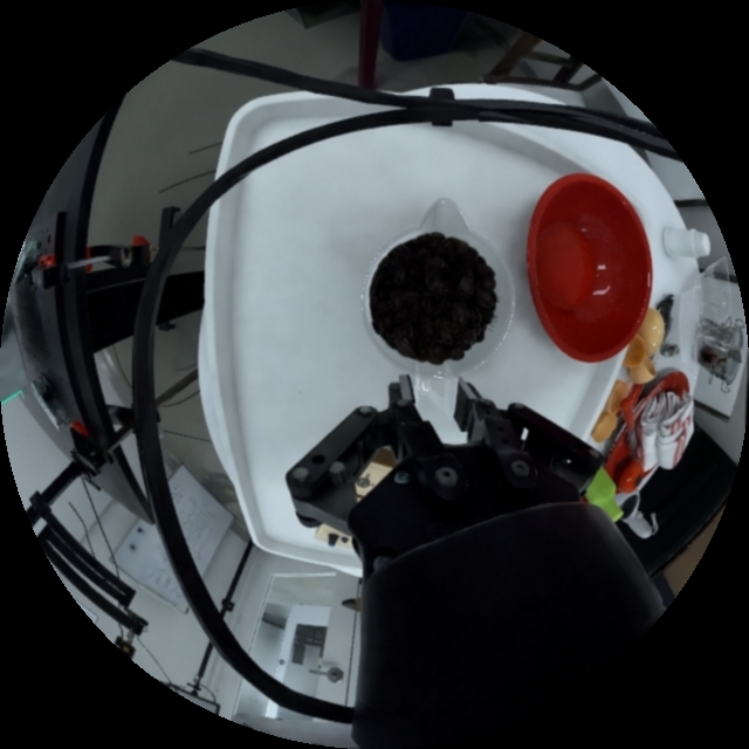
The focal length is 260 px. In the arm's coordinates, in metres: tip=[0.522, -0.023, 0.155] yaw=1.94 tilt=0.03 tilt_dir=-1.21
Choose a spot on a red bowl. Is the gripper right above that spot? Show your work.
Red bowl: pixel (578, 289)
Going straight down, the gripper lands at: (416, 352)
Error right in the picture ≈ 0.169 m
Error up in the picture ≈ 0.076 m
Picture right, in the arm's axes = (cos(yaw), sin(yaw)) = (cos(1.94), sin(1.94)) = (-0.361, 0.933)
Picture up, in the arm's axes = (-sin(yaw), cos(yaw)) = (-0.933, -0.361)
Move = error right · picture right + error up · picture up = 0.169 · (-0.361, 0.933) + 0.076 · (-0.933, -0.361) = (-0.132, 0.130) m
New position = tip + move = (0.522, -0.023) + (-0.132, 0.130) = (0.390, 0.107) m
Distance to move = √((-0.132)² + 0.130²) = 0.185 m
Lined up (within 0.02 m)? 0.185 ≥ 0.02, so no
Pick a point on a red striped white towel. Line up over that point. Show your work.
Red striped white towel: pixel (660, 432)
Going straight down, the gripper lands at: (416, 352)
Error right in the picture ≈ 0.396 m
Error up in the picture ≈ -0.091 m
Picture right, in the arm's axes = (cos(yaw), sin(yaw)) = (cos(1.94), sin(1.94)) = (-0.361, 0.933)
Picture up, in the arm's axes = (-sin(yaw), cos(yaw)) = (-0.933, -0.361)
Move = error right · picture right + error up · picture up = 0.396 · (-0.361, 0.933) + (-0.091) · (-0.933, -0.361) = (-0.058, 0.402) m
New position = tip + move = (0.522, -0.023) + (-0.058, 0.402) = (0.464, 0.379) m
Distance to move = √((-0.058)² + 0.402²) = 0.406 m
Lined up to begin with (within 0.02 m)? 0.406 ≥ 0.02, so no
